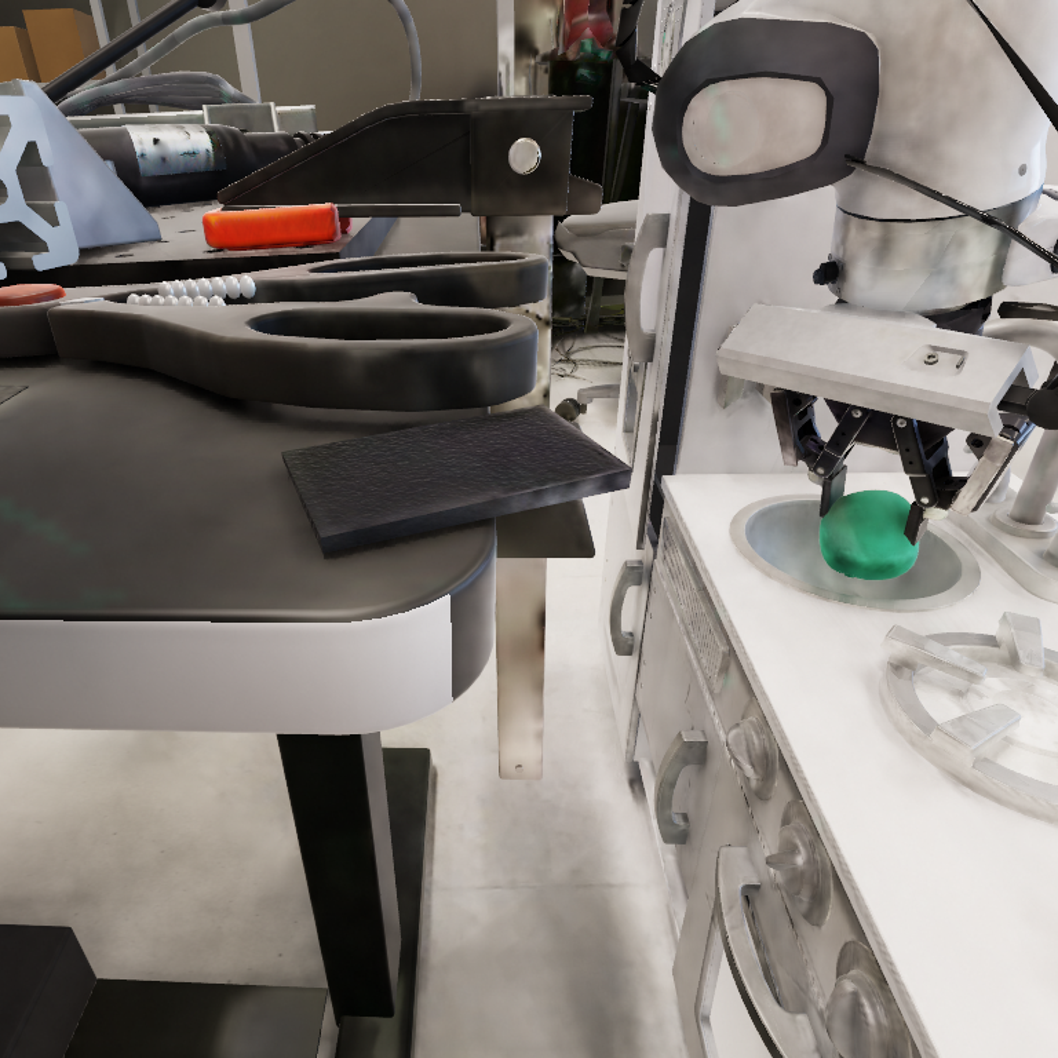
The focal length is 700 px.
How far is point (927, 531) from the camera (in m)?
0.543
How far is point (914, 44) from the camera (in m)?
0.301
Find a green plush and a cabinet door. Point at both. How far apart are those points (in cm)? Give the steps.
Green plush: at (843, 532), depth ≈ 48.4 cm
Cabinet door: at (678, 725), depth ≈ 61.3 cm
Difference in the image plane ≈ 18.3 cm
Depth difference = 61.3 - 48.4 = 12.9 cm
Total distance = √(difference in the image plane² + depth difference²) = √(18.3² + 12.9²) = 22.4 cm
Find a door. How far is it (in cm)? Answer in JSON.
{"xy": [642, 374], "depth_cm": 67.3}
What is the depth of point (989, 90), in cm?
29.7
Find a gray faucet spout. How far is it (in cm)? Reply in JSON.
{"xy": [1054, 445], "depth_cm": 47.9}
